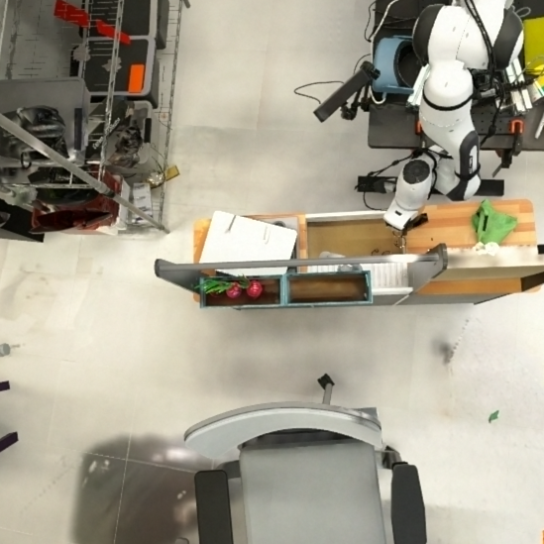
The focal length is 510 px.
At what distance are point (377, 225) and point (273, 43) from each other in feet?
4.01

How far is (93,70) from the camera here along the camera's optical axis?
220.8 centimetres

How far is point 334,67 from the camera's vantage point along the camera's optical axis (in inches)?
95.43

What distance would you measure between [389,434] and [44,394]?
1595 mm

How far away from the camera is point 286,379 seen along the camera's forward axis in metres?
2.25

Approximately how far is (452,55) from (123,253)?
1771 millimetres

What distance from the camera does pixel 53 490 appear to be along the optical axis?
231.3 cm

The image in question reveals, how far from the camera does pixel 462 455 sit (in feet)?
6.97

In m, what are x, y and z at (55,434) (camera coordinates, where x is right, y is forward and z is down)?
(-1.014, 2.348, 0.761)

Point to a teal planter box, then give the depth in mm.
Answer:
(337, 281), 1605 mm

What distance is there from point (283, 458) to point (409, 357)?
0.77 m

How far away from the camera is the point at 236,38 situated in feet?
8.24

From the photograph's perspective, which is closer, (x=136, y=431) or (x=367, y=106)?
(x=367, y=106)

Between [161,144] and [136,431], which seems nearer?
[136,431]

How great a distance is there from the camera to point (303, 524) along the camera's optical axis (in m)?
1.70

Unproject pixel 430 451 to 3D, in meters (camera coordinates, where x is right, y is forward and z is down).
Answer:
(0.650, 2.140, 0.738)

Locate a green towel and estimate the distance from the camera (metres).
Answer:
(497, 226), 1.648 metres

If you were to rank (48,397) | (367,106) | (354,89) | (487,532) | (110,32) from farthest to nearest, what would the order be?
1. (48,397)
2. (110,32)
3. (487,532)
4. (367,106)
5. (354,89)

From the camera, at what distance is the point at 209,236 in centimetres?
174.1
